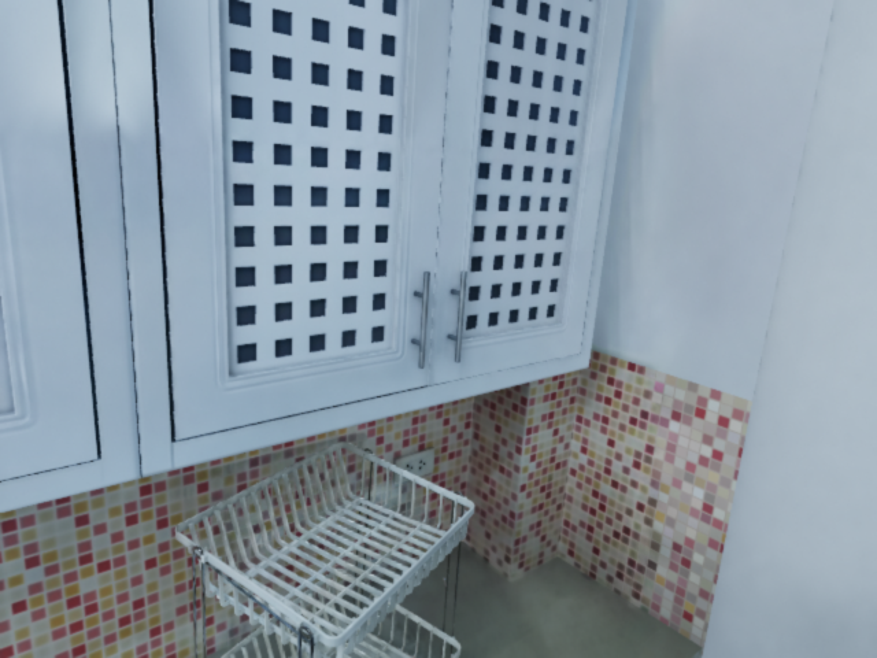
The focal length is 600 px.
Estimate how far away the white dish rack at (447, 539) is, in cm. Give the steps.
Real size ≈ 43.1 cm
Opposite edges: (188, 549), (460, 549)
Size in pixels = 460 − 188 = 272 px
Distance = focal length × real size / size in pixels = 600 × 43.1 / 272 = 95.1 cm
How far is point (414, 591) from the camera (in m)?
1.449
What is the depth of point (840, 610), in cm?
110.3
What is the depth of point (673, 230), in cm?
125.9
